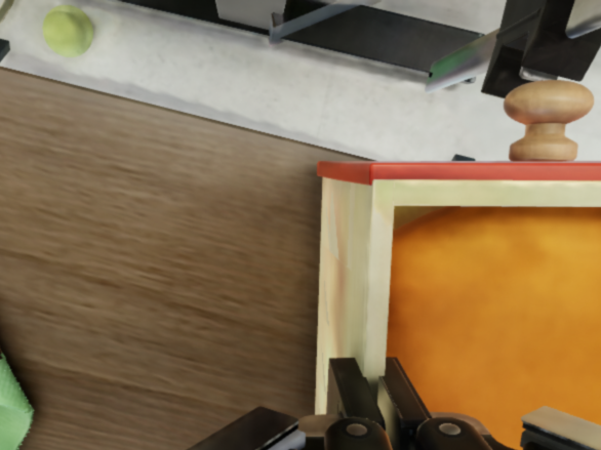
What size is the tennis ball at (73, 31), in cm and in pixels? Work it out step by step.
Real size ≈ 6.3 cm
Opposite edges: (43, 31), (93, 31)
Size in pixels = 93 - 43 = 50 px
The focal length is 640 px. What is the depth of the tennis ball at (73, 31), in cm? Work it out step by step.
Depth = focal length * real size / size in pixels = 640 * 6.3 / 50 = 80.6 cm
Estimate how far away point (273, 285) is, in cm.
24.9
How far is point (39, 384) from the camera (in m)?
0.257
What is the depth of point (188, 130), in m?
0.236
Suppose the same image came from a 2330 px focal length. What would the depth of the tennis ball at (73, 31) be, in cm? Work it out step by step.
Depth = focal length * real size / size in pixels = 2330 * 6.3 / 50 = 293.6 cm
